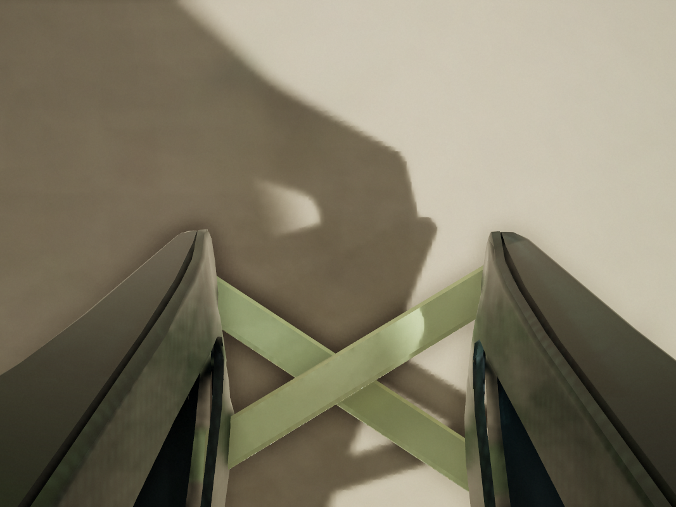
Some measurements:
Please tell me the depth of the point at (426, 456) as seen from the camera. Report lengths in meters. about 0.099m
The point at (201, 360) is how far from the camera (meters)? about 0.082m
I'd like the distance from the camera to the point at (481, 499). Report lengths in meters. about 0.087m
closest to cam between the point at (531, 303) and the point at (414, 426)? the point at (531, 303)
How far apart, point to point, are the point at (481, 499) and the point at (287, 352) (meters)? about 0.028m
So how far away from us is the point at (489, 396) in this picture (meters)? about 0.097m
What's the distance to the point at (287, 352) from the camera position (meters)? about 0.101m
